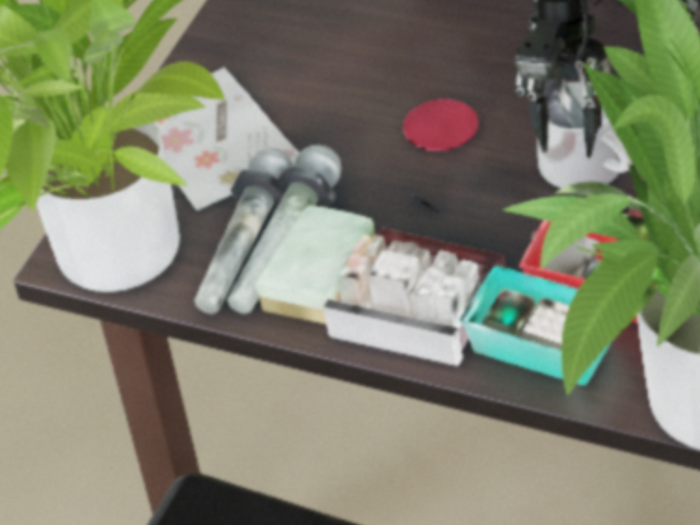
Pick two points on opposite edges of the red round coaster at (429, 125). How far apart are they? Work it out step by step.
Real size ≈ 8.8 cm
Edge pixels: (403, 124), (477, 124)
Size in the image = 477 - 403 = 74 px
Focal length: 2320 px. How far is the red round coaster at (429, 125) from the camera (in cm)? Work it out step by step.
Distance from the camera = focal length × real size / size in the image = 2320 × 8.8 / 74 = 275.9 cm
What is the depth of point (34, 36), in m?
2.439
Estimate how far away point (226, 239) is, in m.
2.652
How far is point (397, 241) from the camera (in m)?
2.551
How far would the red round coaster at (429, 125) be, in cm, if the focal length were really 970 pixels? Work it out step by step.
Distance from the camera = focal length × real size / size in the image = 970 × 8.8 / 74 = 115.4 cm
